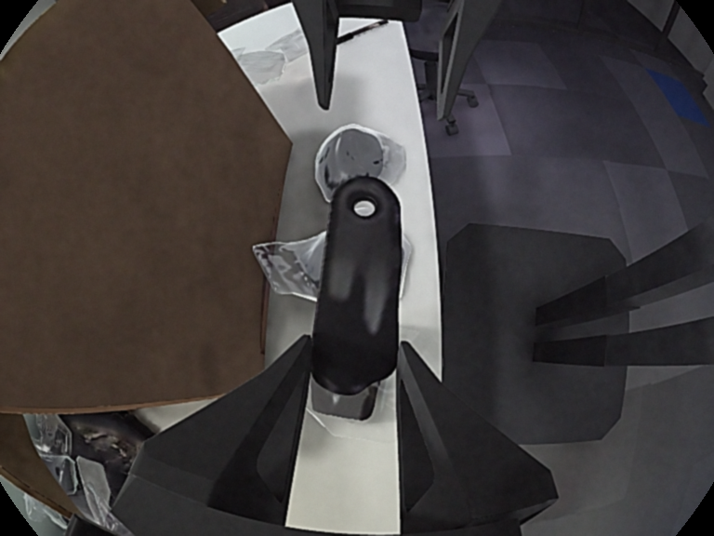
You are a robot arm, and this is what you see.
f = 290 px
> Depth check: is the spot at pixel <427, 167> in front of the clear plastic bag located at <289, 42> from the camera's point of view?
Yes
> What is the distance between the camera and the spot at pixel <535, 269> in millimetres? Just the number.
691
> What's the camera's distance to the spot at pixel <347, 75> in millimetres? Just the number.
383
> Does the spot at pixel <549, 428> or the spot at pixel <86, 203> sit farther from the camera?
spot at pixel <549, 428>
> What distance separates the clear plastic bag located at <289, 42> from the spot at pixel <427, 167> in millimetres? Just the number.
413
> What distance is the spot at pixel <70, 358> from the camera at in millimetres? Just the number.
87
